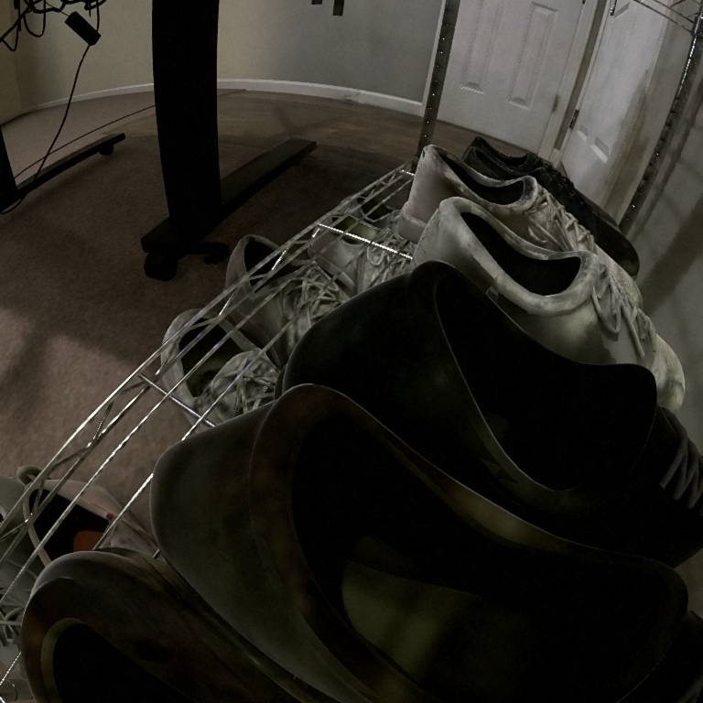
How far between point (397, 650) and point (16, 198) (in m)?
1.210

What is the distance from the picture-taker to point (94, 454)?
0.307 meters

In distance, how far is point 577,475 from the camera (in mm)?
161

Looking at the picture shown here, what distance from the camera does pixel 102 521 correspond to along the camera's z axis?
0.234 m

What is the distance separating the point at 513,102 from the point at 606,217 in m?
1.521

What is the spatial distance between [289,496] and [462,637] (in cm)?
9.9

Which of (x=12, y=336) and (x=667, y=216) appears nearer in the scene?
(x=667, y=216)

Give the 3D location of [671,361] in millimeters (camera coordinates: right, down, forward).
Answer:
(249, 7, 196)

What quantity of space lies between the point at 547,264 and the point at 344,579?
9.63 inches

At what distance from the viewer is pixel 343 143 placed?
1060 mm

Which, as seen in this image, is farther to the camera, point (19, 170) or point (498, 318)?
point (19, 170)

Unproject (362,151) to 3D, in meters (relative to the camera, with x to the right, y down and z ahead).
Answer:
(0.037, -0.645, 1.015)

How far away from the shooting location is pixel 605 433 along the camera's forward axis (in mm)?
181

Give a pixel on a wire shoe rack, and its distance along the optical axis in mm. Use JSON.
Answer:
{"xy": [449, 5], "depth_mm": 334}

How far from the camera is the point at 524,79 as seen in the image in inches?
49.11

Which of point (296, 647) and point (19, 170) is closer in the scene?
point (296, 647)

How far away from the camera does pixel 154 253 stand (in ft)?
1.530

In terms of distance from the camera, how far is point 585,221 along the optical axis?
34.2cm
